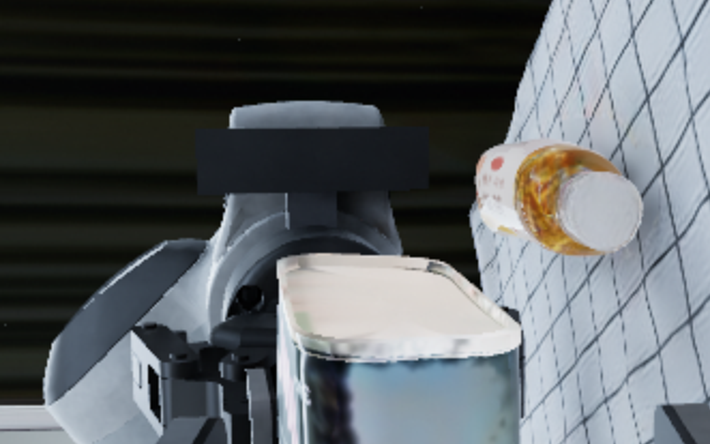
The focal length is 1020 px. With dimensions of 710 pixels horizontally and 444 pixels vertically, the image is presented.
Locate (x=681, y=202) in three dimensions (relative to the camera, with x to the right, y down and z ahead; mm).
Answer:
(148, -9, 456)

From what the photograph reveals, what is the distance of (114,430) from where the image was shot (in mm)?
481

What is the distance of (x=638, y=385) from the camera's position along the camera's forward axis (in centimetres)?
51.7

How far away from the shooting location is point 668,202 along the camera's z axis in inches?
18.60

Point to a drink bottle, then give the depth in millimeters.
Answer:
[522, 202], 514 millimeters

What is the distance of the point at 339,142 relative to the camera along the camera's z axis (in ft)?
1.313

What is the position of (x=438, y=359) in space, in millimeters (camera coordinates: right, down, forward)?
(16, 26, 196)

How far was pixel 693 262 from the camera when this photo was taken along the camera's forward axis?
0.443 m

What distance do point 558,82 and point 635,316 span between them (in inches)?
7.48

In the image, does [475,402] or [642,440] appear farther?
[642,440]

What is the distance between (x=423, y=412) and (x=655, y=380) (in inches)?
13.01

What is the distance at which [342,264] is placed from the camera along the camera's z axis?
0.283 m

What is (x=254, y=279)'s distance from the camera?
37.8cm

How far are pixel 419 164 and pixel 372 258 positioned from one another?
12.7 centimetres

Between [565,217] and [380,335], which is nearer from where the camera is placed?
[380,335]

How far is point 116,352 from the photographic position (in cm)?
47.7

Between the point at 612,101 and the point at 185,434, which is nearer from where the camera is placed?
the point at 185,434

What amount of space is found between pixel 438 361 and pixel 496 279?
0.683 metres
